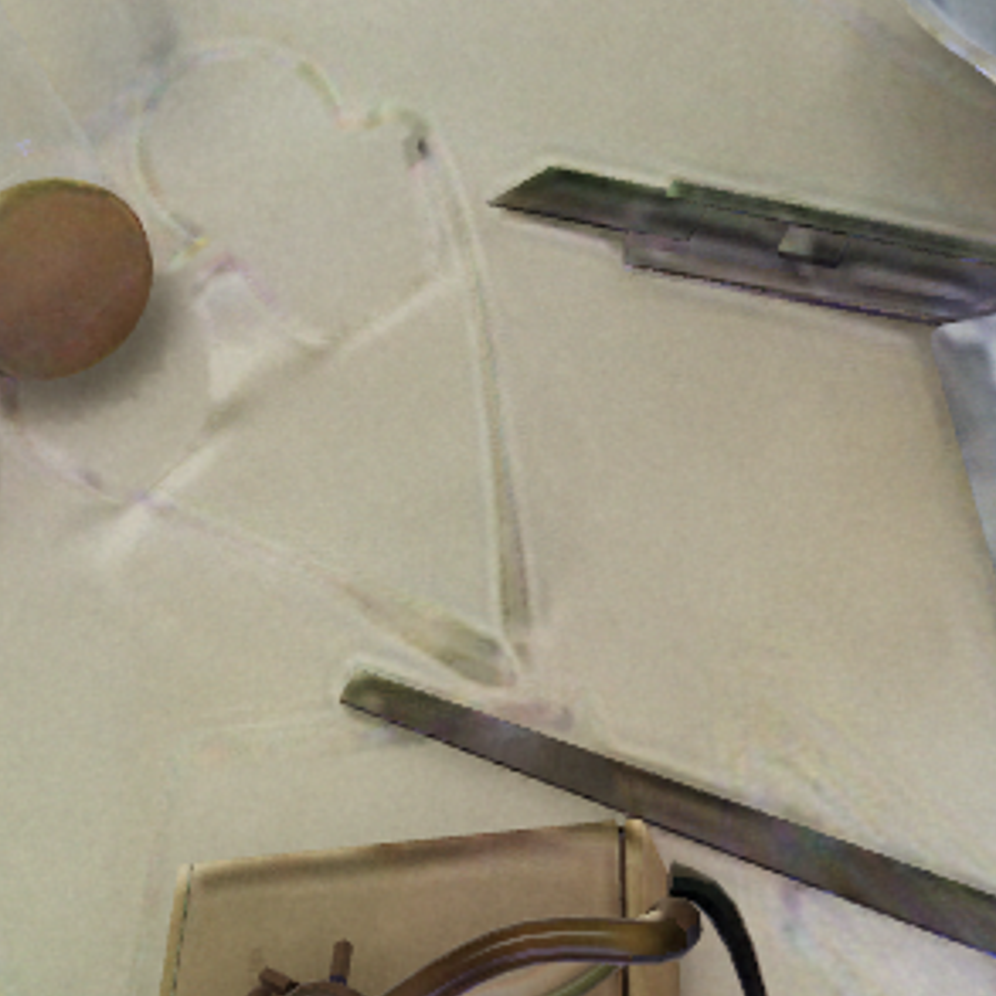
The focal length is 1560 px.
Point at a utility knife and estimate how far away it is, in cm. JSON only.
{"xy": [865, 253], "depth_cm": 38.8}
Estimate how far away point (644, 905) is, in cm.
27.7
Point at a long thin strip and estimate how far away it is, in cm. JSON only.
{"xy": [868, 871], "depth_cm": 30.2}
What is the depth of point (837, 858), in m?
0.305
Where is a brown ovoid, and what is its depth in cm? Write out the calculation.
Location: (11, 283)
Endpoints: (44, 177), (44, 380)
Size in the image = 380 - 177 = 203 px
True size ~ 5.6 cm
Distance from the camera = focal length * true size / size in the image = 1560 * 5.6 / 203 = 43.0 cm
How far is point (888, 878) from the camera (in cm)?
30.0
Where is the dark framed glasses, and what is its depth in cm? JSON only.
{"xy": [572, 950], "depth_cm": 23.5}
